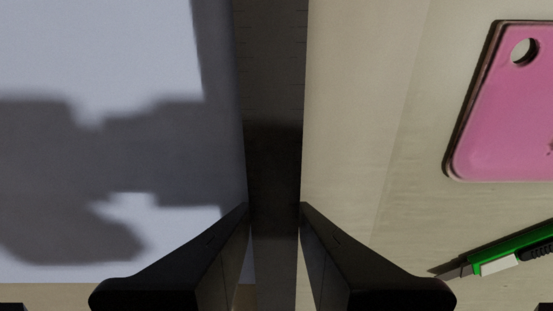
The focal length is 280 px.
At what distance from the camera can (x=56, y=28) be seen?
0.115m

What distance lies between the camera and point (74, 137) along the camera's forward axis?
142mm

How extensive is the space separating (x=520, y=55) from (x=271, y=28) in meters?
0.116

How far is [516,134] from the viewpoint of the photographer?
0.143m

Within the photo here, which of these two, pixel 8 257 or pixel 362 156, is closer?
pixel 362 156

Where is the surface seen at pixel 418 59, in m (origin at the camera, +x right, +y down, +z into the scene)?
(0.064, -0.044, 0.125)

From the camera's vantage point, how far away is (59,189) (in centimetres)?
16.0

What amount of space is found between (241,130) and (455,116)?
109mm

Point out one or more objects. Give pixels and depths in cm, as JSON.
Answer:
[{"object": "green craft knife", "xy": [490, 264], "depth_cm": 18.9}, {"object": "silver metal ruler", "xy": [267, 116], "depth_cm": 11.4}]

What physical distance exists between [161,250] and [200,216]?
0.045 meters

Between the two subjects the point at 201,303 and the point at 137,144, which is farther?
the point at 137,144

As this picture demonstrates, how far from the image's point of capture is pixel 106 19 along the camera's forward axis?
113 mm

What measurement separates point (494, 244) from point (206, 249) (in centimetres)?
20.6

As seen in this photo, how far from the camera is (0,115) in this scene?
0.444 feet

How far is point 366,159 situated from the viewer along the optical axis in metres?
0.153

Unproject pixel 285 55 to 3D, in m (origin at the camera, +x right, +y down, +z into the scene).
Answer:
(0.003, -0.037, 0.101)

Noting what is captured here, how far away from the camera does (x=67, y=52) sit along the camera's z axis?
0.393 feet

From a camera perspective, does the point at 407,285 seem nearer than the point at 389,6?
Yes
